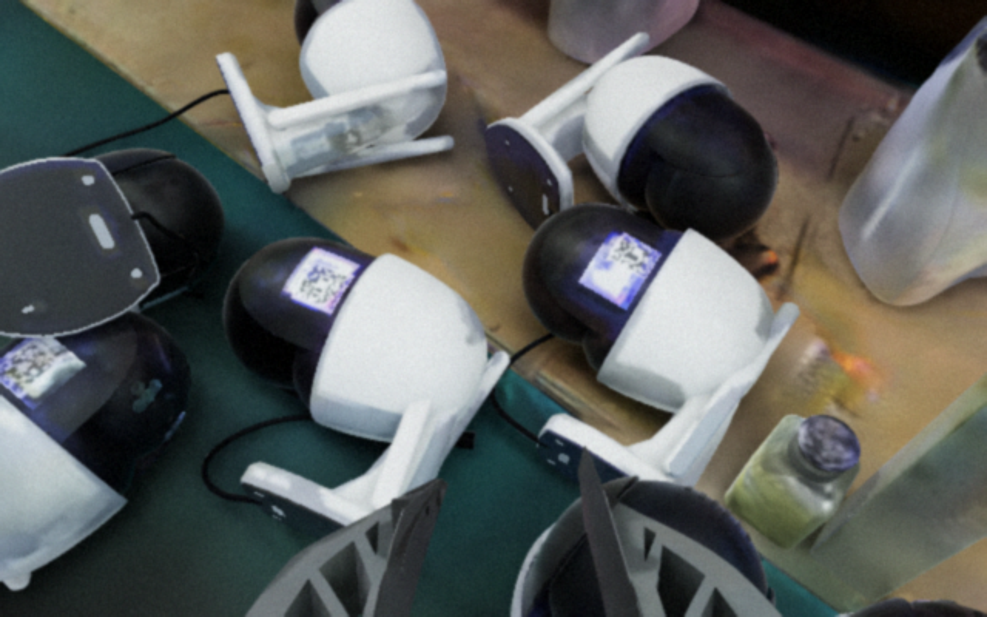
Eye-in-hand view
* **the small green container at pixel [815, 471] horizontal side vs hand:** right
* **TCP to the small green container at pixel [815, 471] along tool axis:** 18.8 centimetres
* **pixel [25, 264] left/right from fingers:** left by 23.6 centimetres
* **pixel [110, 582] distance from fingertips:** 35.6 centimetres
* **forward TCP travel left to pixel [764, 340]:** 24.6 centimetres
